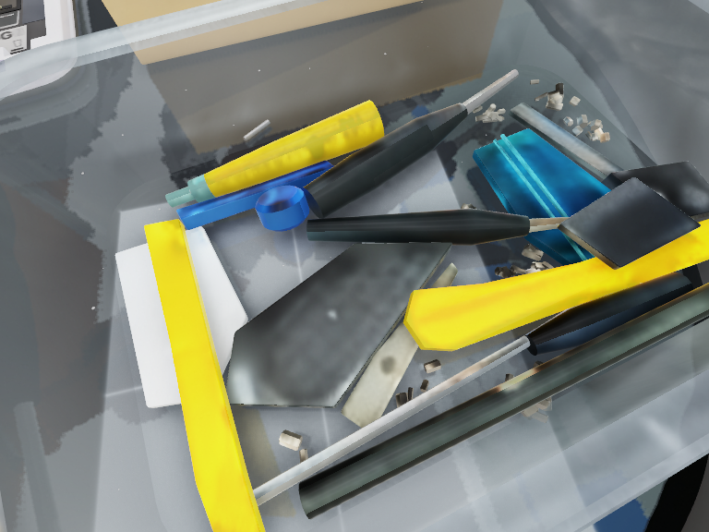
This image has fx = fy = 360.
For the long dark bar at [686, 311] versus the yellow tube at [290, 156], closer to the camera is the long dark bar.
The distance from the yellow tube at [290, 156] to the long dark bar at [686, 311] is 0.104 metres.
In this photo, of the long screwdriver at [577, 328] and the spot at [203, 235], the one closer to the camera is the long screwdriver at [577, 328].
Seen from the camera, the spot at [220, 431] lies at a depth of 0.072 metres.
